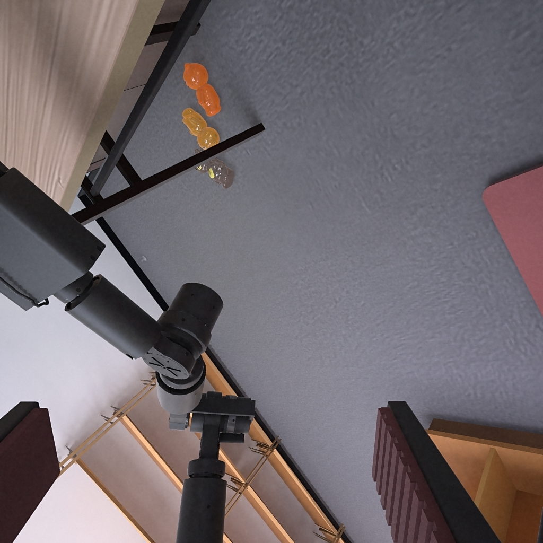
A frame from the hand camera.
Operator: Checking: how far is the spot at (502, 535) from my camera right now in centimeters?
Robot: about 113.0 centimetres
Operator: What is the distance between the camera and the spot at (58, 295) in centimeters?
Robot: about 33.5 centimetres
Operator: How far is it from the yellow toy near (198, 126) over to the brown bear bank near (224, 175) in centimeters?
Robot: about 18.5 centimetres
